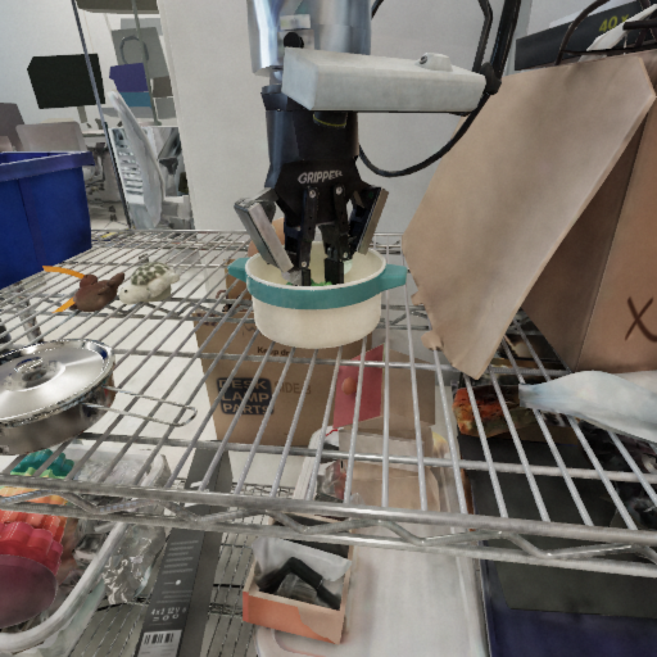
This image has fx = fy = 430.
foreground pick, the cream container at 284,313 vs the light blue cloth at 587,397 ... the light blue cloth
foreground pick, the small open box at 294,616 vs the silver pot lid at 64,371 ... the silver pot lid
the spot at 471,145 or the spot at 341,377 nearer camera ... the spot at 471,145
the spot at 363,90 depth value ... 23.9cm
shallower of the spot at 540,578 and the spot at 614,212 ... the spot at 614,212
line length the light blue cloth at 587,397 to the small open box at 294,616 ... 44.8cm
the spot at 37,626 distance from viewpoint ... 59.3cm
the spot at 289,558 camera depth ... 55.8cm
